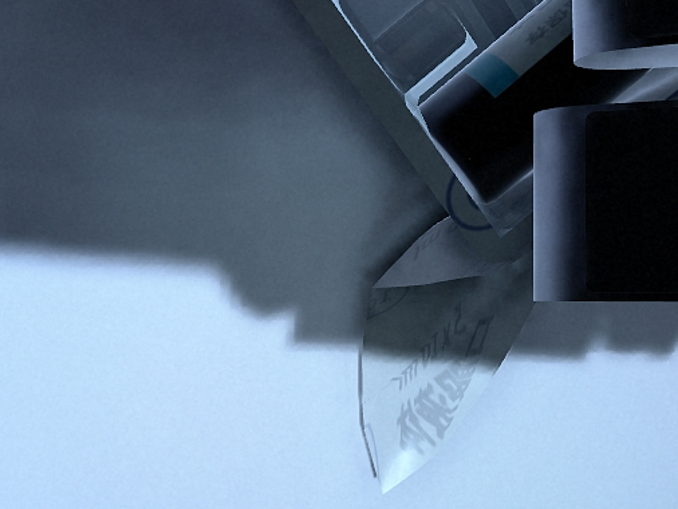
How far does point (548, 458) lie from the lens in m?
0.22

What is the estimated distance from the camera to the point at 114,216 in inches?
6.62

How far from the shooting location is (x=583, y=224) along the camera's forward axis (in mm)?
134

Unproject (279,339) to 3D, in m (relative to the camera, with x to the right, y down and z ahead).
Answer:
(-0.010, 0.014, 0.186)

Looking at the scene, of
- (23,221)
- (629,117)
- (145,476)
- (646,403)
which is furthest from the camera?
(646,403)

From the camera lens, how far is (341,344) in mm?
191

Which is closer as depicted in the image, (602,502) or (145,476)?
(145,476)

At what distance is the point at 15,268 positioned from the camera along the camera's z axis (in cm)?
16.6

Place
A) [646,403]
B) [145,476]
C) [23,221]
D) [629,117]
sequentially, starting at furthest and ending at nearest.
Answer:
[646,403] → [145,476] → [23,221] → [629,117]

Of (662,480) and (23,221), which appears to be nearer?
(23,221)

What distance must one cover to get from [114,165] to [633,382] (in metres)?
0.11

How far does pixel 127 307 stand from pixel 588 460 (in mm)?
98

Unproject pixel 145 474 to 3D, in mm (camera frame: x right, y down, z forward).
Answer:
(-32, 36, 188)

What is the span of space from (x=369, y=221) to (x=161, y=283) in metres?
0.03

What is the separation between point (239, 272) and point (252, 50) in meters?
0.04

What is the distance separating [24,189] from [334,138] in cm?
4.6

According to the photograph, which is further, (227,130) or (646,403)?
(646,403)

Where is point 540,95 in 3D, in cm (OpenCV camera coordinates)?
(2.8, -2.2, 16.3)

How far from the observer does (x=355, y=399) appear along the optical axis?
7.74 inches

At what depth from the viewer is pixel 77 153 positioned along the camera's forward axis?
16.2 centimetres

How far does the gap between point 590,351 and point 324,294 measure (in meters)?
0.06

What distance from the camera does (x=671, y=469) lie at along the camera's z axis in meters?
0.23

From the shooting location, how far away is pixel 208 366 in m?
0.18
